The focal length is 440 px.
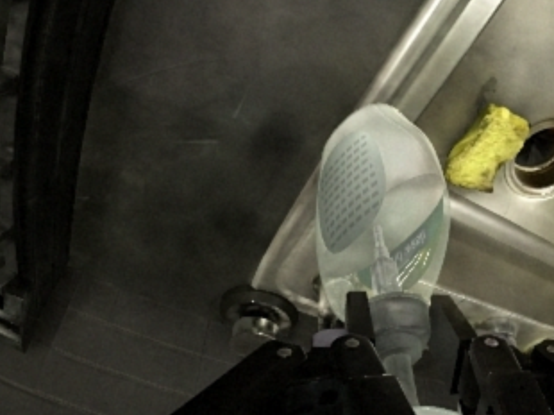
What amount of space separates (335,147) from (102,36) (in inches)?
7.04

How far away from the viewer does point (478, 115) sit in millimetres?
419

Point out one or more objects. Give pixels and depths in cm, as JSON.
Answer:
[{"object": "yellow sponge", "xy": [479, 154], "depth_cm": 42.4}]

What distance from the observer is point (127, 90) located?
11.89 inches

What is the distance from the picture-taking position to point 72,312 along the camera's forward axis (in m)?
0.406

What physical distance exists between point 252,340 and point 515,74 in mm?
373

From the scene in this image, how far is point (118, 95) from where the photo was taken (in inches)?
12.02

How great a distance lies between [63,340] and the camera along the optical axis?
38.0 cm

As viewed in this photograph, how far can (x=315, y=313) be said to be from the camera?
43.6 centimetres

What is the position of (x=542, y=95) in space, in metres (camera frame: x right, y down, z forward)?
(0.279, -0.121, 0.395)

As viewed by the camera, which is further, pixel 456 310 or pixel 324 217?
pixel 324 217

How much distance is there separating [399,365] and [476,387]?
0.038m

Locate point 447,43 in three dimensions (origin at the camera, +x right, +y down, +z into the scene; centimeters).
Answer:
(10.7, -10.6, 25.3)

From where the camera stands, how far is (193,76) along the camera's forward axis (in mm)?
291

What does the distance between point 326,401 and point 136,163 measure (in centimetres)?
27.9

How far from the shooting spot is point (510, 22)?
1.142 feet

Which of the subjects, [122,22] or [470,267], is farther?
[470,267]
